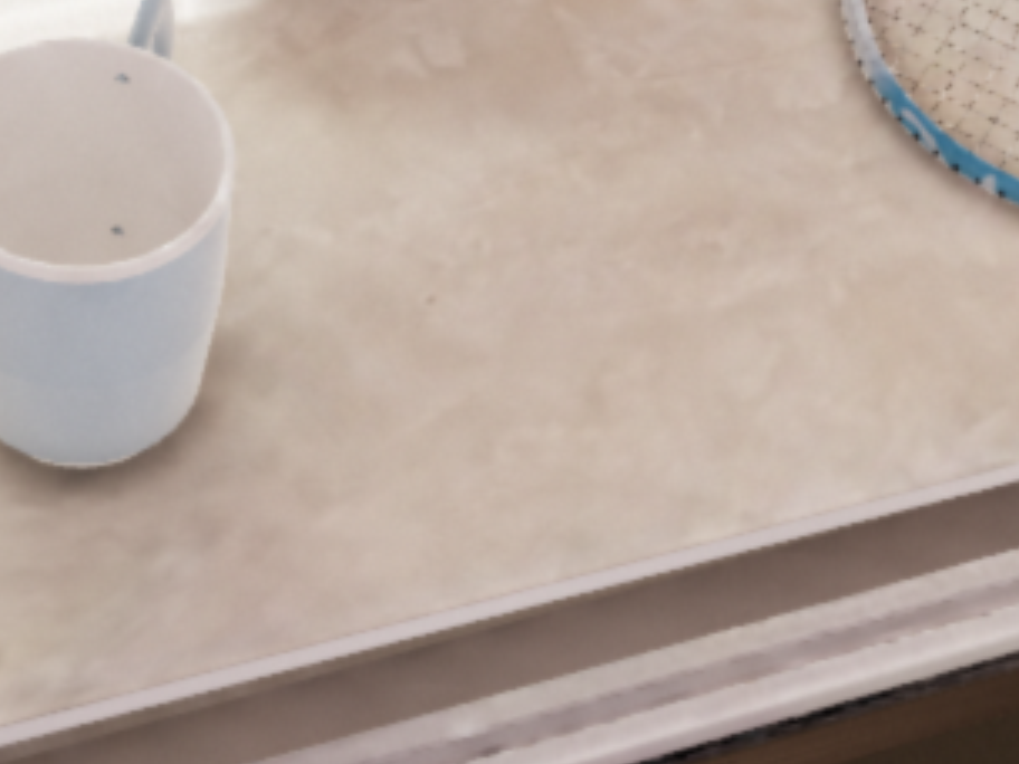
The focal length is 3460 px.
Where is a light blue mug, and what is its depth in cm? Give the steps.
Location: (118, 139)
Edges: (41, 40), (143, 448)
Apparent size = √((143 − 41)² + (448 − 40)²) = 421 px
Physical size ≈ 12.3 cm
Depth = focal length × physical size ÷ apparent size = 3460 × 12.3 ÷ 421 = 101.1 cm
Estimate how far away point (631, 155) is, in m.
1.123
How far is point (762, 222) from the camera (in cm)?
111.7
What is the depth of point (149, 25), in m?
0.980
